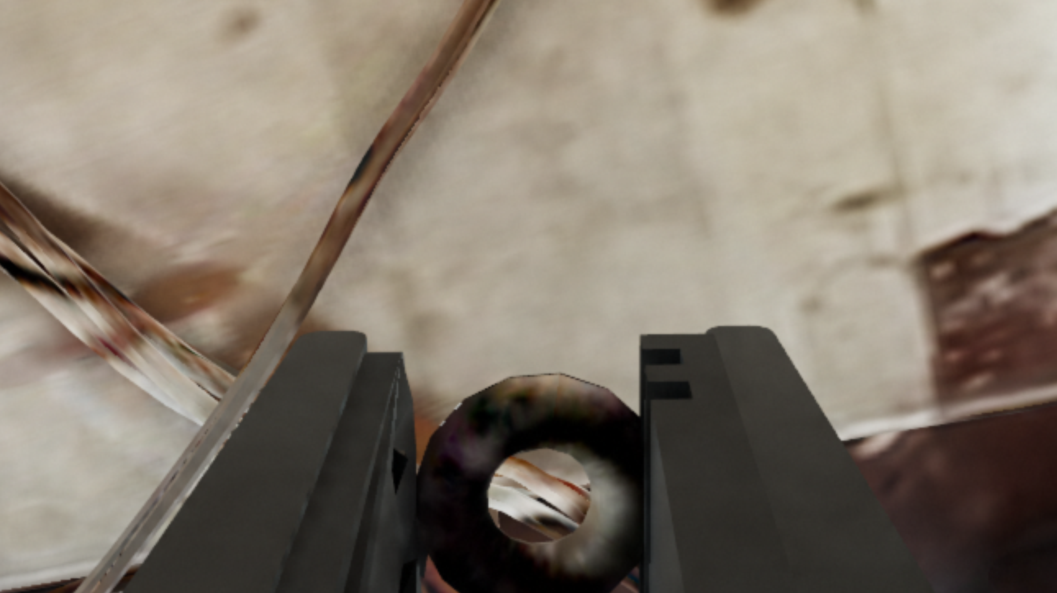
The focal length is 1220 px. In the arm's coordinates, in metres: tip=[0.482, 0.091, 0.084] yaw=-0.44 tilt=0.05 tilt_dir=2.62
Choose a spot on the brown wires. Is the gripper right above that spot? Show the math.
Brown wires: pixel (86, 303)
Going straight down, the gripper lands at: (586, 109)
Offset right in the image ~ -0.061 m
Offset up in the image ~ -0.021 m
Image right, in the arm's axes = (cos(yaw), sin(yaw)) = (cos(-0.44), sin(-0.44)) = (0.905, -0.426)
Image up, in the arm's axes = (-sin(yaw), cos(yaw)) = (0.426, 0.905)
Move = offset right * image right + offset up * image up = -0.061 * (0.905, -0.426) + (-0.021) * (0.426, 0.905) = (-0.064, 0.007) m
Target = tip + move = (0.482, 0.091) + (-0.064, 0.007) = (0.418, 0.098) m
Distance to move = sqrt((-0.064)**2 + 0.007**2) = 0.064 m
Lined up (within 0.02 m)? 0.064 >= 0.02, so no
